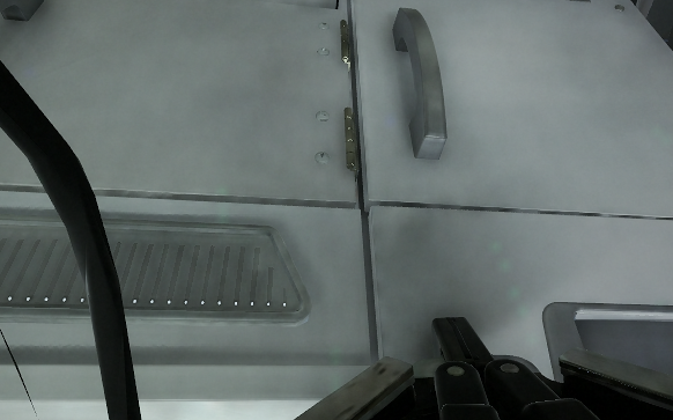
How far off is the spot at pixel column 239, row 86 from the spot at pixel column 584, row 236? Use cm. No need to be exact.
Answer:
The distance is about 20 centimetres.
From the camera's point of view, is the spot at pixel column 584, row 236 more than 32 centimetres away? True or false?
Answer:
false
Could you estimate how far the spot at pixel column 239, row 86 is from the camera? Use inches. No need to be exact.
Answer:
10 inches, roughly.
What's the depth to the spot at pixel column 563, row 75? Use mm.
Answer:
294 millimetres or so.
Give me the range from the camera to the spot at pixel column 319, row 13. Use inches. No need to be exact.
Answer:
Estimated at 12 inches.
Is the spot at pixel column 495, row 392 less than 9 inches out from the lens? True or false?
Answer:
true
